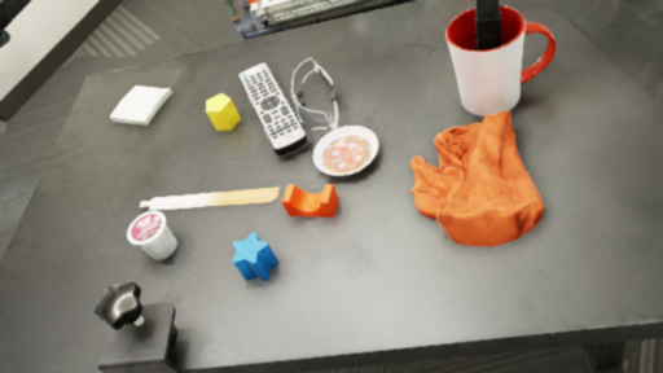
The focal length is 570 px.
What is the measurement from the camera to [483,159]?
64.5 centimetres

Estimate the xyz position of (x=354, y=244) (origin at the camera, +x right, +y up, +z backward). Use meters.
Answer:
(0.026, -0.066, -0.656)

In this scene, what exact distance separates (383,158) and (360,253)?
0.143 m

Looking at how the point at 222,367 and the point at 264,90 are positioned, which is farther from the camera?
the point at 264,90

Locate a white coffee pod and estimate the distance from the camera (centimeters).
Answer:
(161, 244), 70.0 centimeters

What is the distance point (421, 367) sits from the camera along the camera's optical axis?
4.622 feet

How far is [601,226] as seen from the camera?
0.588m

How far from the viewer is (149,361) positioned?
0.577 metres

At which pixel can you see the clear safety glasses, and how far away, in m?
[314, 115], 0.778 m

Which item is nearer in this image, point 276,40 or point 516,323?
point 516,323

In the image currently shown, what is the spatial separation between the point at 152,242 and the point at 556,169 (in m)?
0.481

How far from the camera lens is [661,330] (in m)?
0.522

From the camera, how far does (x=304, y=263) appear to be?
657 millimetres

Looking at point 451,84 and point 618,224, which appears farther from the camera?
point 451,84

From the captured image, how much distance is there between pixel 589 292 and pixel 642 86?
0.974 ft

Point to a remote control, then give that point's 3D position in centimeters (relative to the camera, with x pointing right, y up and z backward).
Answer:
(258, 90), at (-11.0, 14.5, -86.0)

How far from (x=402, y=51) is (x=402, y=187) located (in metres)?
0.268

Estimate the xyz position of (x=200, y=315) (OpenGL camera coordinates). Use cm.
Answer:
(-14.9, -14.6, -64.9)

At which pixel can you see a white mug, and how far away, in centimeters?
(496, 75), 67.0 centimeters

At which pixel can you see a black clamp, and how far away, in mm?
(143,351), 585 mm

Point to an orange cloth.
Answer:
(508, 206)

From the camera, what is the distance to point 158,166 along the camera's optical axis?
841mm

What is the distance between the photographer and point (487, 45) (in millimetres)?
659
